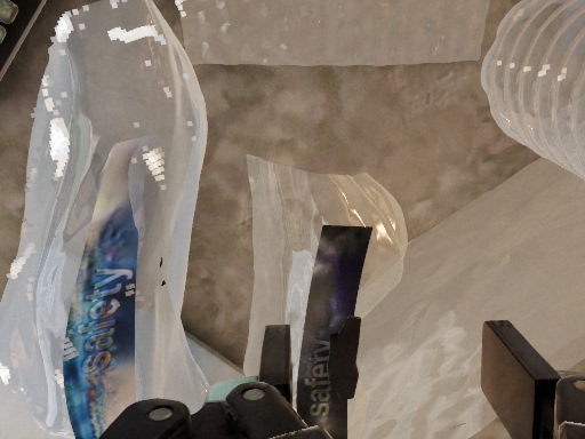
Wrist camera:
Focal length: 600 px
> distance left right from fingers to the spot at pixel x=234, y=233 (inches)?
Looks like 2.0 inches left.
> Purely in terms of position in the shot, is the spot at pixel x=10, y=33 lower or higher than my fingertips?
In the shot, the spot at pixel x=10, y=33 appears higher than the fingertips.
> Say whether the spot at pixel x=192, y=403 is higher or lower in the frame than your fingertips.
The spot at pixel x=192, y=403 is lower in the frame.
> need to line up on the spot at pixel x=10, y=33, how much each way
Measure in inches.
4.5 inches left and 3.5 inches up in the end effector's frame.
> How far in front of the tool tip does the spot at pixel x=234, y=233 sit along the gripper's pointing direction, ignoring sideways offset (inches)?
Looks like 3.3 inches.
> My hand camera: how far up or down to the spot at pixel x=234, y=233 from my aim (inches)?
The spot at pixel x=234, y=233 is 0.5 inches up.
